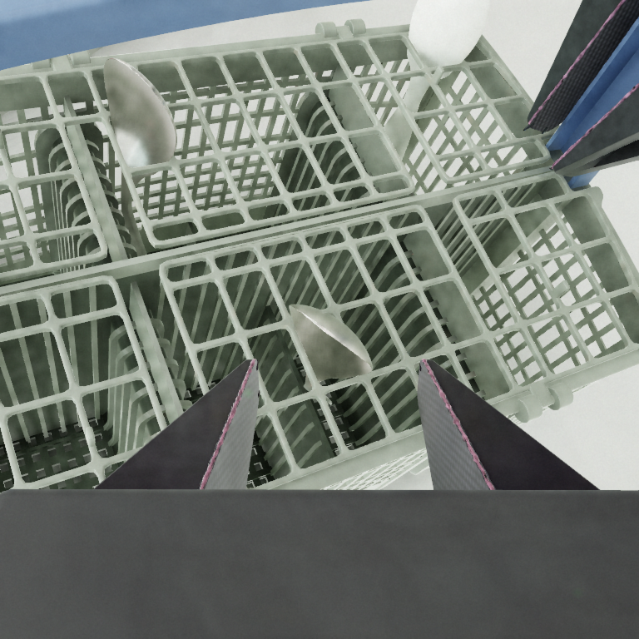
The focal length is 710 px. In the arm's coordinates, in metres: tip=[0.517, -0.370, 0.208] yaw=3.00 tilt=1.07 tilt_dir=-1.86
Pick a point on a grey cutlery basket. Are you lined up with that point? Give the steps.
Grey cutlery basket: at (85, 336)
Where the gripper would land if lowered vertically: (238, 506)
Offset right in the image ≈ -0.062 m
Offset up in the image ≈ 0.033 m
Image right, in the arm's axes = (cos(yaw), sin(yaw)) = (cos(3.00), sin(3.00)) = (-0.990, 0.141)
Image up, in the arm's axes = (-sin(yaw), cos(yaw)) = (-0.141, -0.990)
Move = offset right × image right + offset up × image up = -0.062 × (-0.990, 0.141) + 0.033 × (-0.141, -0.990) = (0.057, -0.041) m
Target = tip + move = (0.517, -0.370) + (0.057, -0.041) = (0.574, -0.411) m
Distance to move = √(0.057² + (-0.041)²) = 0.070 m
Lined up (within 0.02 m)? 0.070 ≥ 0.02, so no
